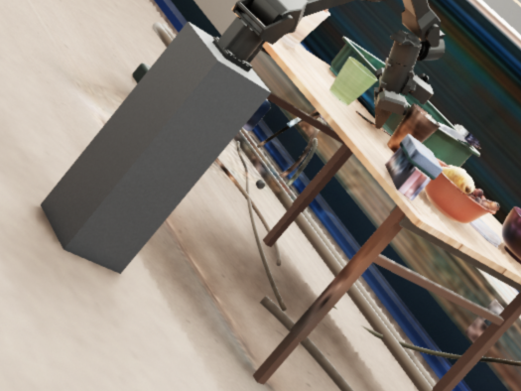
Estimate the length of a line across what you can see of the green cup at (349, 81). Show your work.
True size ≈ 6.6 cm
Edges: (339, 71), (362, 93)
Apparent size = √((362 - 339)² + (93 - 71)²) = 32 px
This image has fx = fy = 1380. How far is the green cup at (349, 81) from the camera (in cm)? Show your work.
Distance from the camera = focal length · true size / apparent size = 1380 · 6.6 / 32 = 284.6 cm
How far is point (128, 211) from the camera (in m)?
2.491
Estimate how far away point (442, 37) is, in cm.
294.3
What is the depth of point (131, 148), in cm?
245.4
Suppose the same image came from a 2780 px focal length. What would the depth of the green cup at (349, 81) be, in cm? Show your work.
Distance from the camera = focal length · true size / apparent size = 2780 · 6.6 / 32 = 573.4 cm
